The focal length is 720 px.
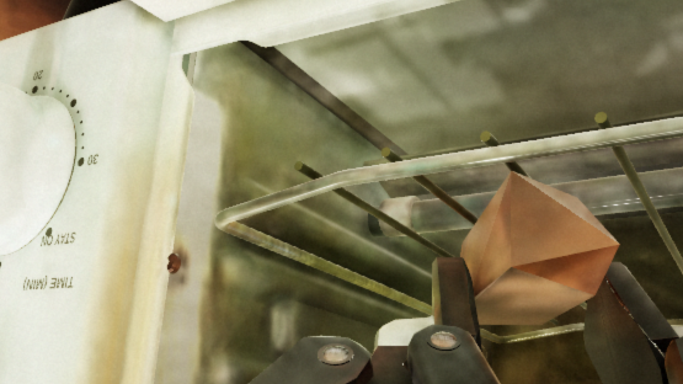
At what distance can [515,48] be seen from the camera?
0.186 metres

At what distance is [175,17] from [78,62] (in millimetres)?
27

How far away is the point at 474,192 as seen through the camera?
0.230 meters

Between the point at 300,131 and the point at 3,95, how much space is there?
7.8 centimetres

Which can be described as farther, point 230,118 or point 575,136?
point 230,118

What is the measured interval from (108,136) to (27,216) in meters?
0.025

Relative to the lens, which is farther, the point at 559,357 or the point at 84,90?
the point at 559,357

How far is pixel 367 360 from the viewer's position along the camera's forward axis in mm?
115

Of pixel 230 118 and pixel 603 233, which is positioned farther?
pixel 230 118

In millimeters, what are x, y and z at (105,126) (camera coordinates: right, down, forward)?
(-53, -15, 164)

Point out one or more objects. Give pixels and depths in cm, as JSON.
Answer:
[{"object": "orange-brown block", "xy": [513, 249], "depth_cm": 13.0}]

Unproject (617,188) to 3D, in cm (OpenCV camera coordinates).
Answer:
(7.7, -0.1, 19.7)

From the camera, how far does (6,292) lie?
0.163 metres

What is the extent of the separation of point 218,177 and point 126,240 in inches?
1.14

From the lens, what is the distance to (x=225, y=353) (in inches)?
6.68

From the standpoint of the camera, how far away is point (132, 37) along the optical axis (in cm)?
16.9

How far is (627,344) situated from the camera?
0.446ft

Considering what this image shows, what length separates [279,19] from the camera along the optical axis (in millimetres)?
159
